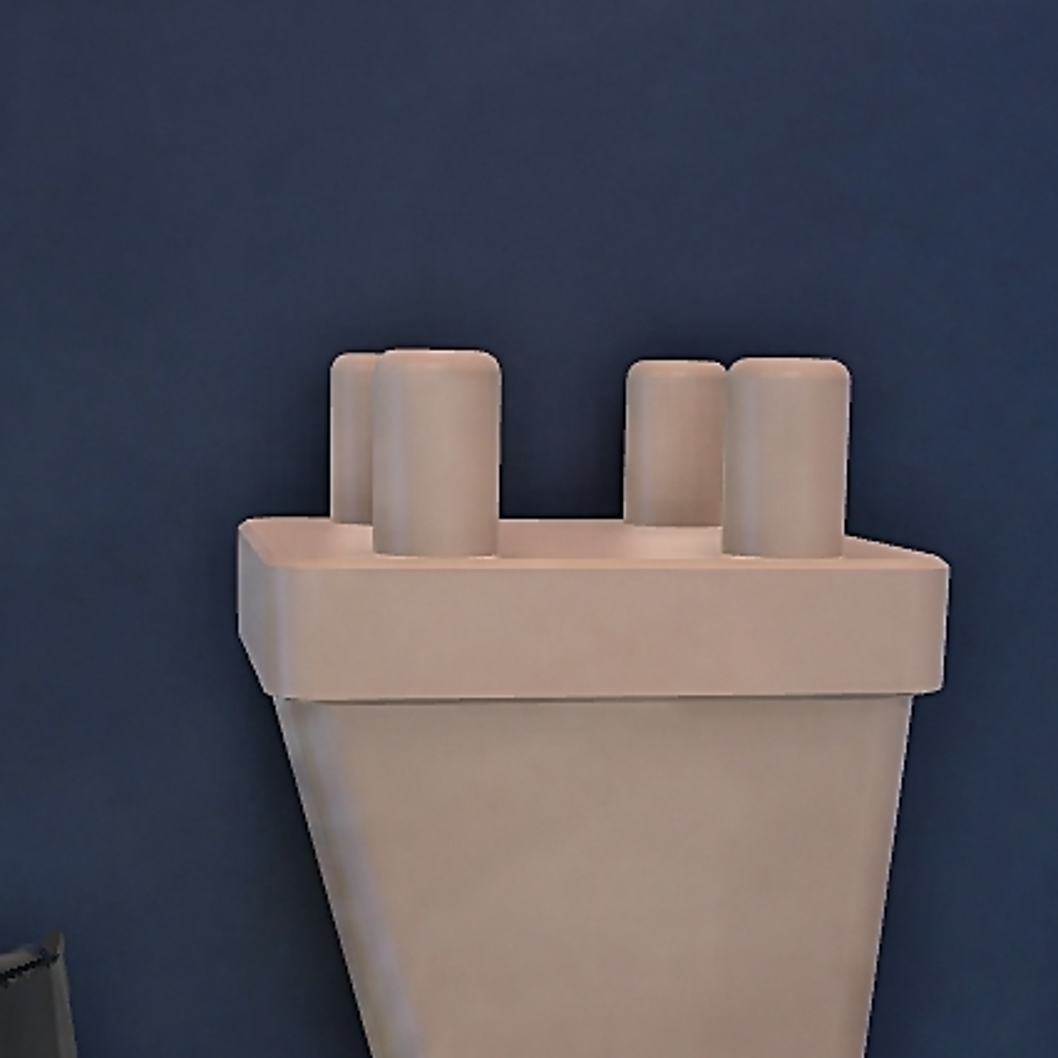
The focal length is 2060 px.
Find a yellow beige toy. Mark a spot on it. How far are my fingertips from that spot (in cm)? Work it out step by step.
Where the fingertips would meet: at (590, 1036), depth ≈ 12.7 cm
Yellow beige toy: at (560, 969), depth ≈ 11.8 cm
Ahead = object depth − fingertip depth = 11.8 − 12.7 = -0.9 cm
Right of the fingertips ≈ -0.2 cm
Down from the fingertips ≈ -0.5 cm
Total distance = √(ahead² + right² + down²) = √((-0.9)² + (-0.2)² + (-0.5)²) = 1.0 cm
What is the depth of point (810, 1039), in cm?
12.2
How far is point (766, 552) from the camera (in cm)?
11.5
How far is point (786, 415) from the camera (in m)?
0.113
